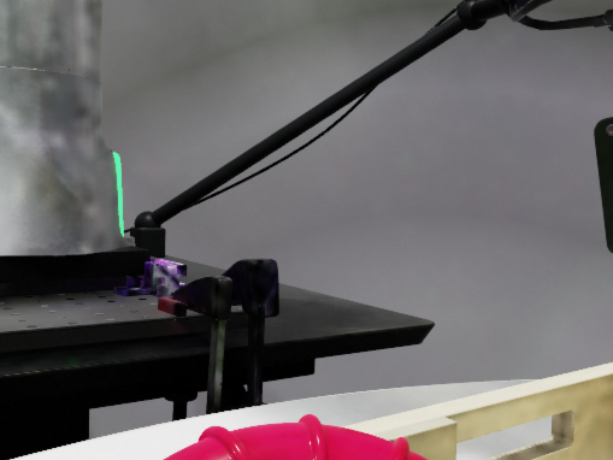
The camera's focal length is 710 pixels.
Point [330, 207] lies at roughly 1.57 metres from the camera.
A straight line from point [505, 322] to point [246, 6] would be 0.90 metres long.
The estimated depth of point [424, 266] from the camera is 1.52 metres.
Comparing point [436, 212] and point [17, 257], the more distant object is point [436, 212].
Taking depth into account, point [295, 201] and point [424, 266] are 0.32 metres apart.
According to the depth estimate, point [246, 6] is 1.60 metres from the camera.
